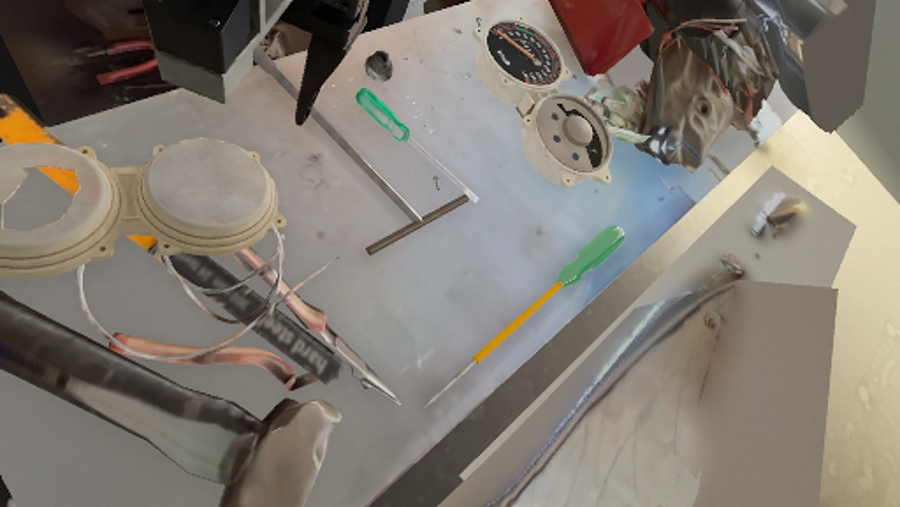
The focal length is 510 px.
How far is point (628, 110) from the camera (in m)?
0.621
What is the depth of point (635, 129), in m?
0.612
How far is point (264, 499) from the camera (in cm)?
30.3
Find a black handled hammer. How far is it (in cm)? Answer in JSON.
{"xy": [201, 440], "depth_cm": 29.4}
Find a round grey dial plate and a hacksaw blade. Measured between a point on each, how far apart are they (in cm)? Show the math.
Round grey dial plate: at (566, 148), depth ~ 49.8 cm
Hacksaw blade: at (269, 330), depth ~ 36.5 cm
Gap in the image plane ~ 28.7 cm
Depth gap = 49.8 - 36.5 = 13.3 cm
Straight-line distance = sqrt(gap in the image plane**2 + depth gap**2) = sqrt(28.7**2 + 13.3**2) = 31.6 cm
